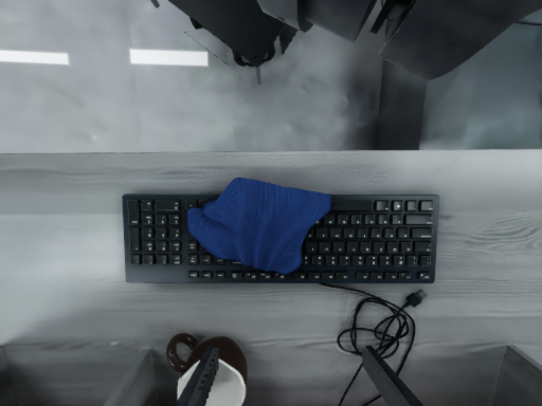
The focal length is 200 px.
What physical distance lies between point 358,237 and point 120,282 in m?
0.377

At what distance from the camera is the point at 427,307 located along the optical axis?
0.336m

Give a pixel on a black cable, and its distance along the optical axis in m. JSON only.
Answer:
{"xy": [418, 297], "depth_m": 0.325}

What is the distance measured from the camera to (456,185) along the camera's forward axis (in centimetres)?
29.8

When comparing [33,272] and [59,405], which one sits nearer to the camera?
[33,272]

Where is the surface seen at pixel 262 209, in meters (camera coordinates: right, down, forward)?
(-0.012, 0.009, 0.270)

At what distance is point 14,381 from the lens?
364mm

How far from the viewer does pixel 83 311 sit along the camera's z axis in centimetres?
33.7

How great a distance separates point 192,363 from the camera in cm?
28.9

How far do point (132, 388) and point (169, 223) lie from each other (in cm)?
25.8

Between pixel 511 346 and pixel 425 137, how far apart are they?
0.593 metres

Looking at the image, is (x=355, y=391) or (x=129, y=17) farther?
(x=129, y=17)

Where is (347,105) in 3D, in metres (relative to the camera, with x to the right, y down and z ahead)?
(0.359, -0.458, 0.952)

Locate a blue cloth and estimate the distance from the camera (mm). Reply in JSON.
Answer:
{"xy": [272, 233], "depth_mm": 275}

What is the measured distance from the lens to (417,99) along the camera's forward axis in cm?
70.4

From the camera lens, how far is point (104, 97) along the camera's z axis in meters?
0.947

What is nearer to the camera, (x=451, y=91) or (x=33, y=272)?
(x=33, y=272)

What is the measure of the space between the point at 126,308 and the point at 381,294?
1.375ft

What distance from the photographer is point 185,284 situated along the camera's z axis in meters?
0.328
